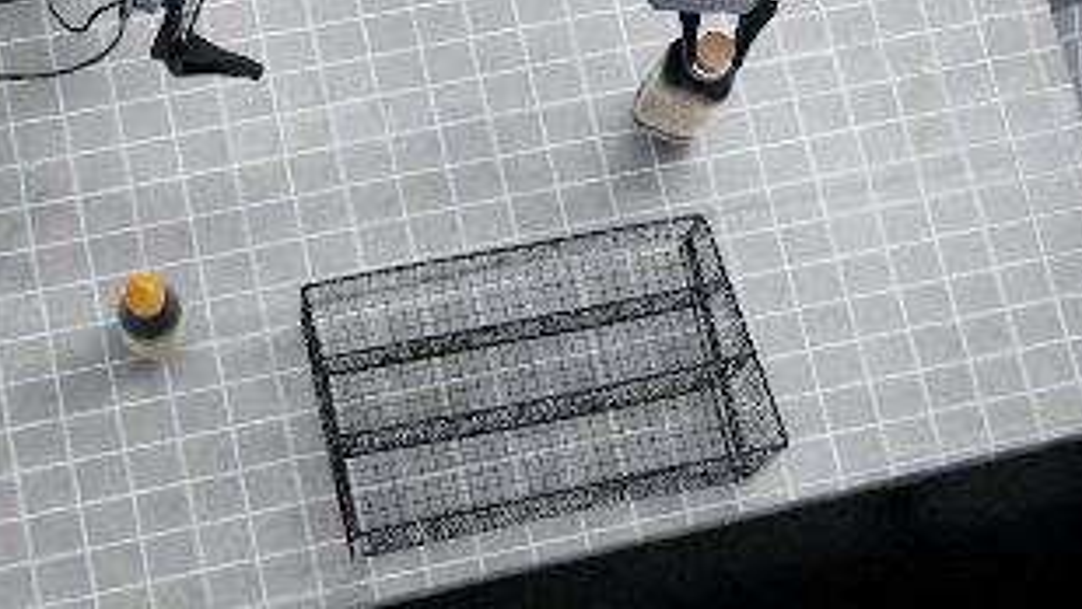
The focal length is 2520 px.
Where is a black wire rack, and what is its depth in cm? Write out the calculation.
Location: (348, 449)
Edges: (322, 426), (749, 338)
Apparent size = √((749 - 322)² + (426 - 338)²) = 436 px
Real size ≈ 37.7 cm
Depth = focal length × real size / apparent size = 2520 × 37.7 / 436 = 217.9 cm
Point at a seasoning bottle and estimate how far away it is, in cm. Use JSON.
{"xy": [148, 337], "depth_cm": 214.6}
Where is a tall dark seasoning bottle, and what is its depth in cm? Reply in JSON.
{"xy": [670, 103], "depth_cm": 219.1}
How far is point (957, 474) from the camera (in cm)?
300.3
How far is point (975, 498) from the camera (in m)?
2.996
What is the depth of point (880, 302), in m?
2.302
